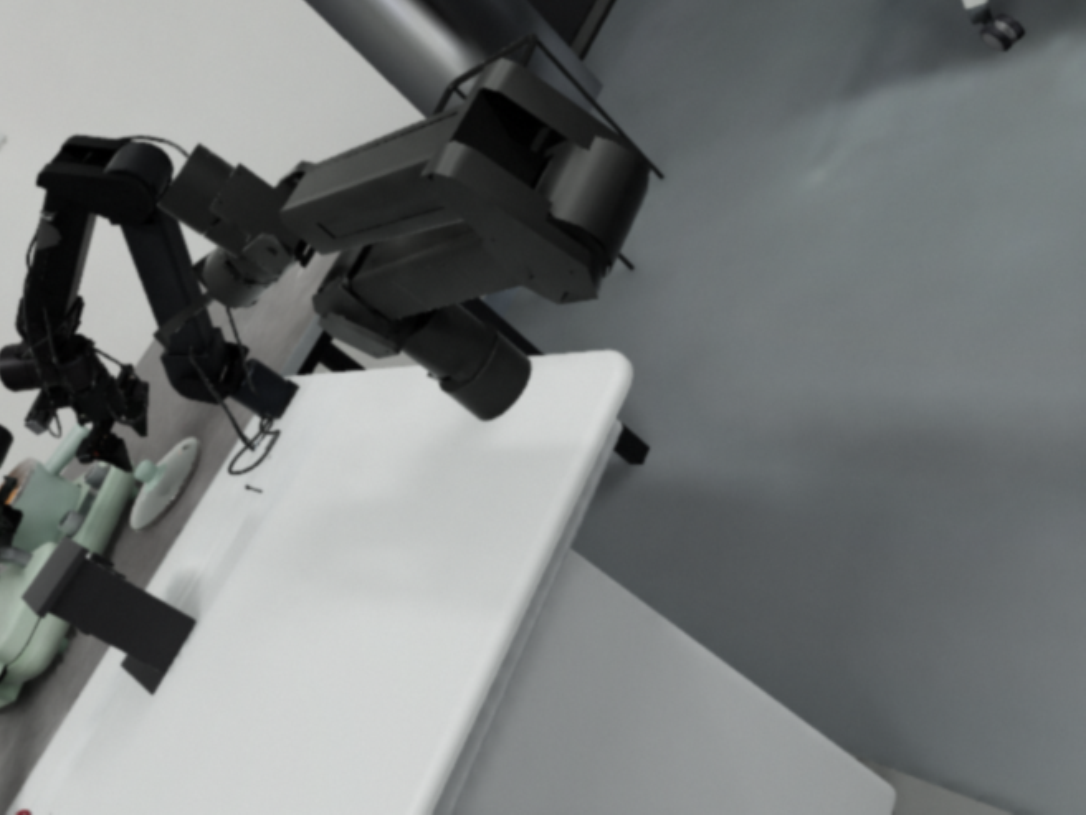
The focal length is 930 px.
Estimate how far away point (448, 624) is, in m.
0.649
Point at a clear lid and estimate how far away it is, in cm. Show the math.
Pixel: (146, 514)
Edge pixels: (128, 522), (193, 436)
Apparent size = sqrt((193 - 128)**2 + (522 - 436)**2) = 108 px
Actual size ~ 15.1 cm
Depth = focal length * actual size / apparent size = 930 * 15.1 / 108 = 130.0 cm
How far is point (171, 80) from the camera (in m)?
2.053
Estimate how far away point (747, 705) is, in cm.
84.4
